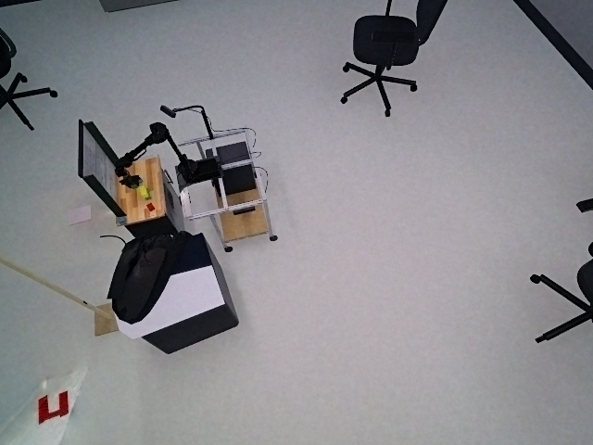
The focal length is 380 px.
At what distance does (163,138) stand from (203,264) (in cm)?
63.6

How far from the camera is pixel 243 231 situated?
7.647ft

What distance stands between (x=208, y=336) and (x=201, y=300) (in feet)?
1.517

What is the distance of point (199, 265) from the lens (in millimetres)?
1887

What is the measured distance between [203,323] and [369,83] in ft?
7.254

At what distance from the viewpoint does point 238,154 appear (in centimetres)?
223.3

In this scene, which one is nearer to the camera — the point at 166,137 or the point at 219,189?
the point at 166,137

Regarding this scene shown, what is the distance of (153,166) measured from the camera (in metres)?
2.123

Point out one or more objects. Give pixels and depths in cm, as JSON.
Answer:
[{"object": "box", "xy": [195, 284], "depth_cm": 183.8}]

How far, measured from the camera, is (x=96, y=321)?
2.243 m

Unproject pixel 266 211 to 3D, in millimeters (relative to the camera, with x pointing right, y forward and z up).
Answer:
(-170, 2124, 60)

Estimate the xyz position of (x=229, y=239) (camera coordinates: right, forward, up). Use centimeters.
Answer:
(-41.3, 230.6, -10.5)

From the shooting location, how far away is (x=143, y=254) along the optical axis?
6.085ft

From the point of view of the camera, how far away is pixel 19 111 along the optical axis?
2.934 meters

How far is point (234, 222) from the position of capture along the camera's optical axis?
2.359 metres

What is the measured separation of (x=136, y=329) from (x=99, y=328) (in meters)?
0.654

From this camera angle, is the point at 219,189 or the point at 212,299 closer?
the point at 212,299

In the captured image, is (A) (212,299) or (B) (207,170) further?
(B) (207,170)
